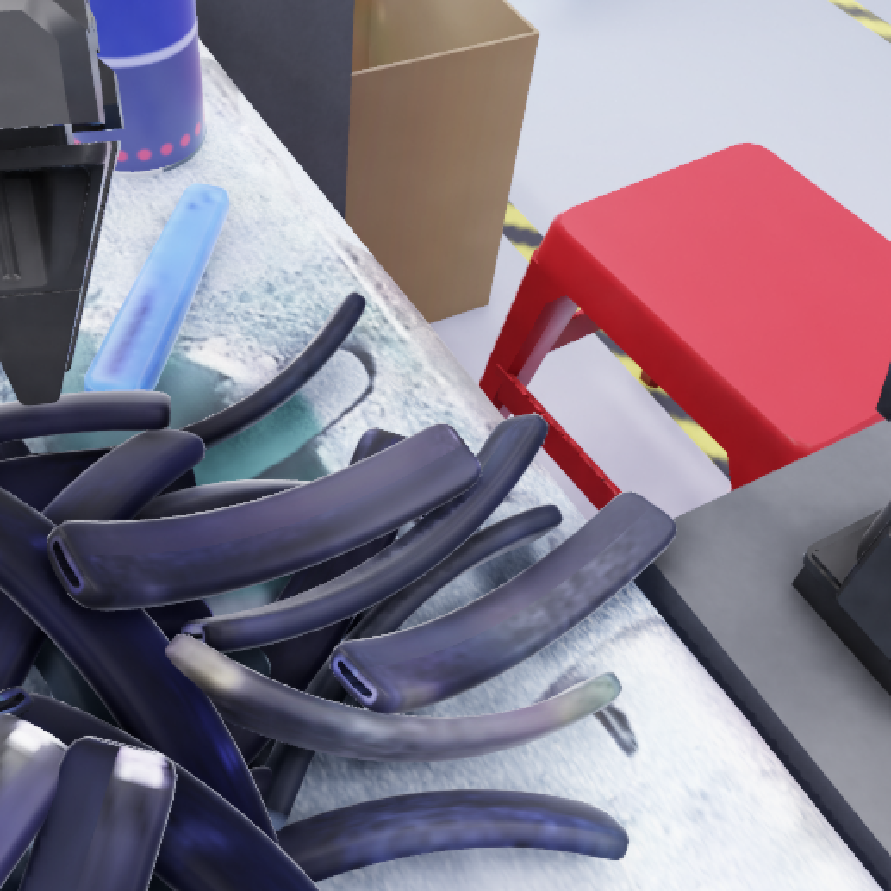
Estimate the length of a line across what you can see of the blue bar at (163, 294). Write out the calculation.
Actual size ≈ 2.4 cm
Edges: (134, 279), (189, 307)
Size in pixels = √((189 - 134)² + (307 - 279)²) = 62 px
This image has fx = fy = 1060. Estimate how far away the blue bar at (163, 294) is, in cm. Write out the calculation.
Distance from the camera = focal length × actual size / size in pixels = 1060 × 2.4 / 62 = 41.0 cm
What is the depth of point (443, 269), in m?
1.41
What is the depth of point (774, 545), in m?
0.38
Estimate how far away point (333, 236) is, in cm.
46.4
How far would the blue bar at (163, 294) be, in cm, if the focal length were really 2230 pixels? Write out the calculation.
Distance from the camera = focal length × actual size / size in pixels = 2230 × 2.4 / 62 = 86.3 cm
